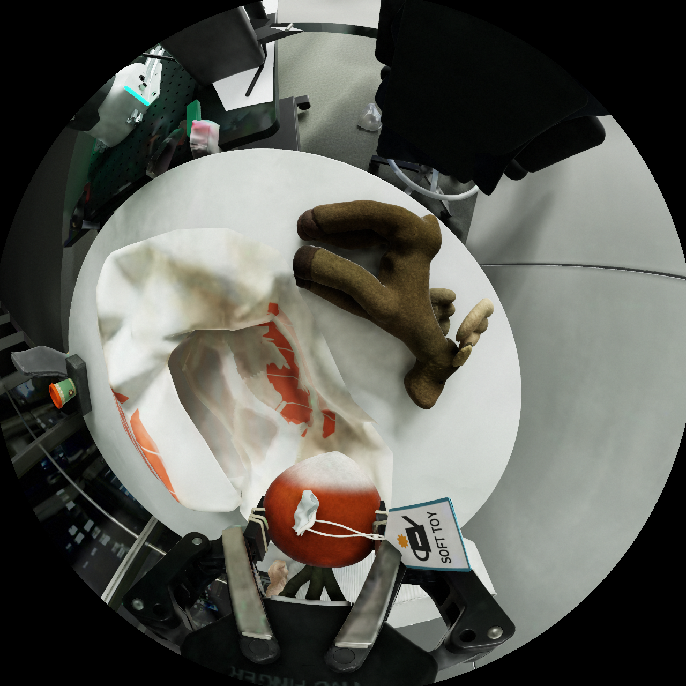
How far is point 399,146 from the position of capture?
46.1cm

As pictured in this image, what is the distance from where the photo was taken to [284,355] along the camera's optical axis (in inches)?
10.00

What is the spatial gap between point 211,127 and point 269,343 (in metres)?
0.317

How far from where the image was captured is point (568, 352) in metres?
0.426

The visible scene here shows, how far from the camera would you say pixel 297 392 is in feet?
0.879

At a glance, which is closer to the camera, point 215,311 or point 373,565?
point 373,565

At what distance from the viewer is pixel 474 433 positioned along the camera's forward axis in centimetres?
28.2

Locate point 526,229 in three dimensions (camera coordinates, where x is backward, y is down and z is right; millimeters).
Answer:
(-660, -427, 692)

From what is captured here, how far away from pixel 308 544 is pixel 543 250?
92.3 centimetres

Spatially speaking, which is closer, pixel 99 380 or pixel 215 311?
pixel 215 311

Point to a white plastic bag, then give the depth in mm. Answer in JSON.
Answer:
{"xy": [237, 366], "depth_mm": 264}

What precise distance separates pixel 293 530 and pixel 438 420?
0.233 meters

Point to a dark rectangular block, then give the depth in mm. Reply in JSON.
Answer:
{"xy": [78, 375], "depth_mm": 262}

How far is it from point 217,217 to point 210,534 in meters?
0.647

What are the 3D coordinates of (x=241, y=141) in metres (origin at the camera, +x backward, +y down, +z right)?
(-0.239, -0.287, -0.144)

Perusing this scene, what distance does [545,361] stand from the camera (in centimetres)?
50.7

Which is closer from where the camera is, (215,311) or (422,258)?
(422,258)

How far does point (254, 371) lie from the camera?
26.5 centimetres

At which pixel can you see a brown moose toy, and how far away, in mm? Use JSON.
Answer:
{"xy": [327, 273], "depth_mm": 180}

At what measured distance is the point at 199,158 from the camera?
0.197 metres
